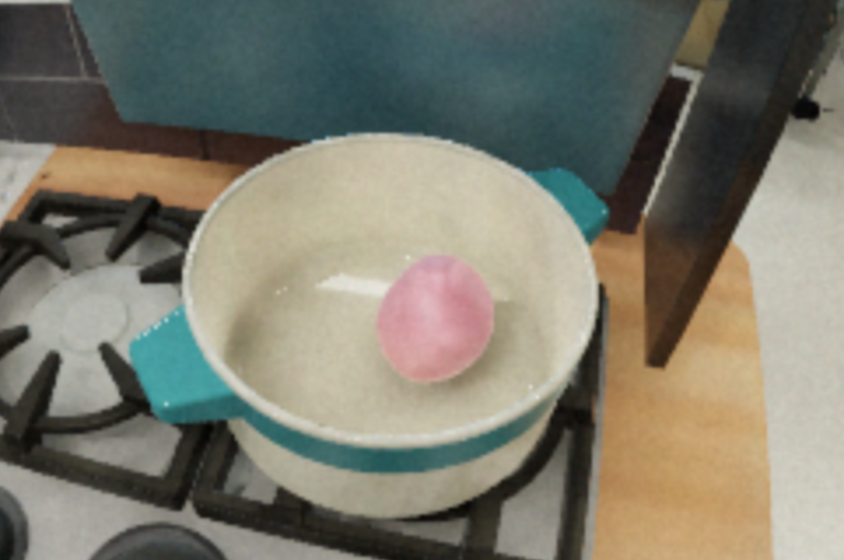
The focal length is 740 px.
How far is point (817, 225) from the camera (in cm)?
124.7
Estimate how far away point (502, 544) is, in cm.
25.2
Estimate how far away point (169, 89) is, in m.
0.293
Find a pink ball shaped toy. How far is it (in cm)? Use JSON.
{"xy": [453, 306], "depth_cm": 22.7}
